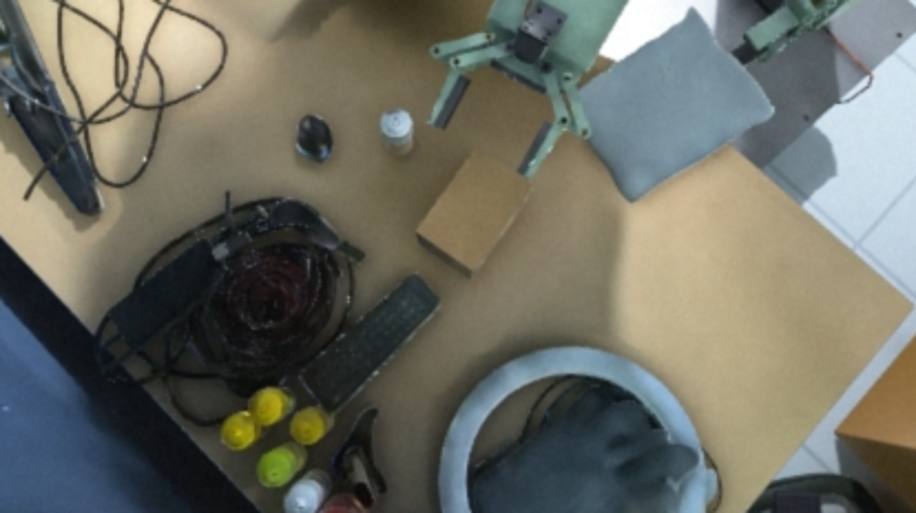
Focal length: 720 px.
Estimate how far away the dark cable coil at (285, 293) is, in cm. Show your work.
Actual size ≈ 11.8 cm
Opposite edges: (219, 327), (331, 271)
Size in pixels = √((331 - 219)² + (327 - 271)²) = 125 px
Distance = focal length · actual size / size in pixels = 720 · 11.8 / 125 = 68.0 cm
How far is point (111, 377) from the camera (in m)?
0.690
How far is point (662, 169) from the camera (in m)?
0.743
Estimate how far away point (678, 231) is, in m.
0.748
